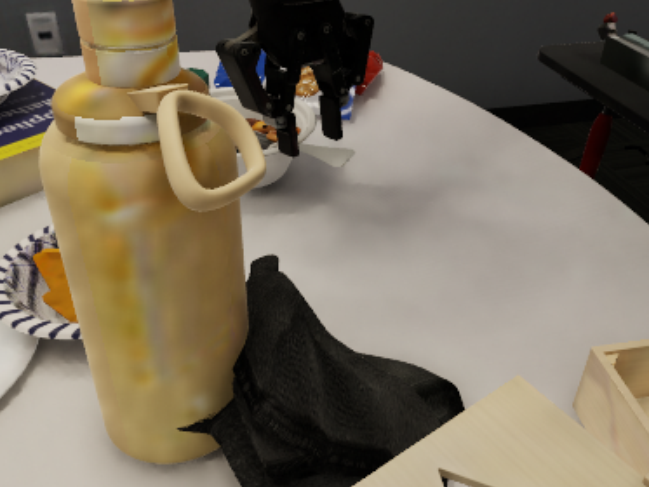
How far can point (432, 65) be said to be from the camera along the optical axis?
89.24 inches

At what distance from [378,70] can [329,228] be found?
1.106 feet

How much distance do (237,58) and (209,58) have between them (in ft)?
1.602

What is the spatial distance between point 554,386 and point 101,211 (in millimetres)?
322

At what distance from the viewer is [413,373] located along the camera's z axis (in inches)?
16.92

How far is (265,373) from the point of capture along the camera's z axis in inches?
15.09

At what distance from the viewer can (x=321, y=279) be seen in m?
0.549

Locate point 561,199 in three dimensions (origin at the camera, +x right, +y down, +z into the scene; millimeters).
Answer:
(243, -45, 655)

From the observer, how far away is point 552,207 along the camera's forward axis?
2.104 ft

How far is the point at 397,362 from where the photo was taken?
0.441m

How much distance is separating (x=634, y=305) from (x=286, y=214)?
0.317 metres

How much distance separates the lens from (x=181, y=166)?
247 mm

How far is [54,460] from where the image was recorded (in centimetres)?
41.5

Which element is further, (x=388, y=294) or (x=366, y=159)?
(x=366, y=159)

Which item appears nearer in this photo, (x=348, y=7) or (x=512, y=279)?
(x=512, y=279)

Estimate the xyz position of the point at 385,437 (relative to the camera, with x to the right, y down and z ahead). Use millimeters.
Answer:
(36, 111, 387)
